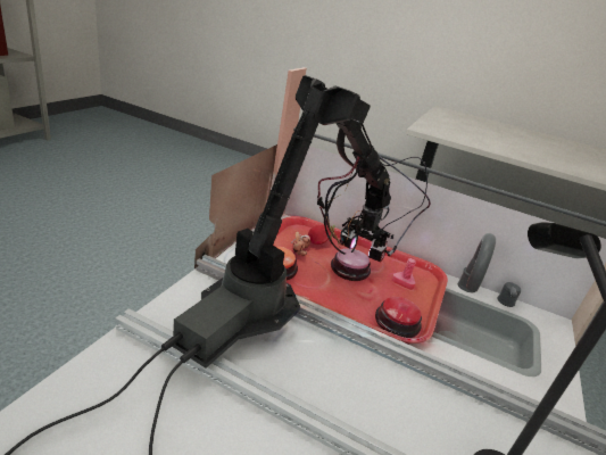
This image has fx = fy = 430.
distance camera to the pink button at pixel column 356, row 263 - 0.9 meters
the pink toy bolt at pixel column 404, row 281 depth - 0.9 meters
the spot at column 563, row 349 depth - 0.8 meters
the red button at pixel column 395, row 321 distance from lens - 0.8 meters
